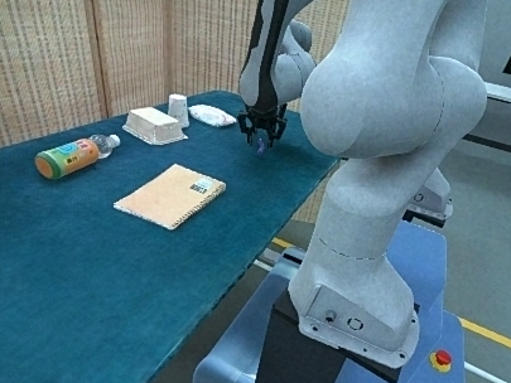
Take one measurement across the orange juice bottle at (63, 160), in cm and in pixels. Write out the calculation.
Real size ≈ 18.1 cm
Endpoints: (37, 169), (114, 144)
Size in the image = √((114 − 37)² + (169 − 144)²) = 81 px
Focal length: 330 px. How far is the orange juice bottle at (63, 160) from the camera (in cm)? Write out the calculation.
Depth = focal length × real size / size in the image = 330 × 18.1 / 81 = 73.7 cm
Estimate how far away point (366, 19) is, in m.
0.314
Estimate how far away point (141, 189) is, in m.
0.743
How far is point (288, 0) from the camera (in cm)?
53.4
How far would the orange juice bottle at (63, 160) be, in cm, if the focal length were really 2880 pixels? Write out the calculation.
Depth = focal length × real size / size in the image = 2880 × 18.1 / 81 = 643.6 cm
